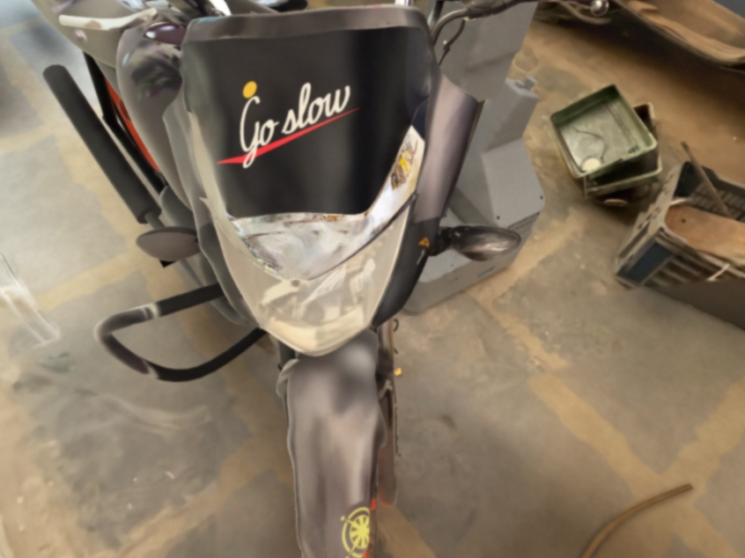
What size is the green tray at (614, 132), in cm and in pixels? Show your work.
True span ≈ 35.7 cm
Edge pixels: (561, 151), (636, 114)
Span in the image = √((636 − 561)² + (151 − 114)²) = 84 px
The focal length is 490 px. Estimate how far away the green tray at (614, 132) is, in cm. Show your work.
Distance from the camera = focal length × true span / span in the image = 490 × 35.7 / 84 = 208.2 cm
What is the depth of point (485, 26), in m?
1.001
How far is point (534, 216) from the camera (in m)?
1.546
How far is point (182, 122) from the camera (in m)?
0.654
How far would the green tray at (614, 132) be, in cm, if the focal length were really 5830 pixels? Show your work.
Distance from the camera = focal length × true span / span in the image = 5830 × 35.7 / 84 = 2477.8 cm
